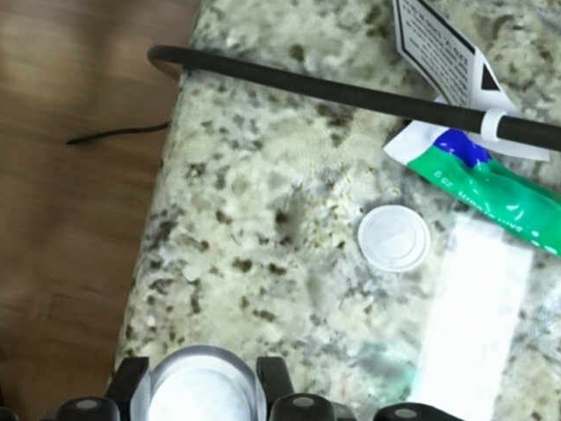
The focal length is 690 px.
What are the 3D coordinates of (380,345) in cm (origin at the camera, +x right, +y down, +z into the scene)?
(4.7, 6.4, 33.2)

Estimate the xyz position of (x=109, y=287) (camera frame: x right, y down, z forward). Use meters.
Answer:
(-0.294, 0.132, 1.166)

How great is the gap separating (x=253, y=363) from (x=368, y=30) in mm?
167

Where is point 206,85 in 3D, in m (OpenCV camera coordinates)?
(-0.036, -0.060, 0.323)

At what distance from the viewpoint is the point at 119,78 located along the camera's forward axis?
3.750 ft

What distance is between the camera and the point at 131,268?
116.4 centimetres

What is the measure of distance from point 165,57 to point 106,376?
954 millimetres

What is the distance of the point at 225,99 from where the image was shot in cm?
32.4

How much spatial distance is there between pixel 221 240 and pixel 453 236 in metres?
0.109

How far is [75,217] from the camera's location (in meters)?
1.158

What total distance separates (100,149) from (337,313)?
89.8 centimetres

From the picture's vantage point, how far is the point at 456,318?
33.1cm

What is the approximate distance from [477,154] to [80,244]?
3.147 ft

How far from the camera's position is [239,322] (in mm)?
331

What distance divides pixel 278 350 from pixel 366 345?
0.042 metres

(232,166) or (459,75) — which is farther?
(232,166)

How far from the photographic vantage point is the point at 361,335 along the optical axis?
332 mm

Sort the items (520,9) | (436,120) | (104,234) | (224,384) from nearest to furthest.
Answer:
(224,384) → (436,120) → (520,9) → (104,234)

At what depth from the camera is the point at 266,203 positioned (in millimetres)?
327

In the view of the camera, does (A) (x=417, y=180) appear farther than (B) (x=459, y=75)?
Yes

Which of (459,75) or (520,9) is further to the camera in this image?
(520,9)

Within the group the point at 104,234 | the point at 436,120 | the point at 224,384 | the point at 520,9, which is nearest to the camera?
the point at 224,384

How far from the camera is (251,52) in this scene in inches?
12.70
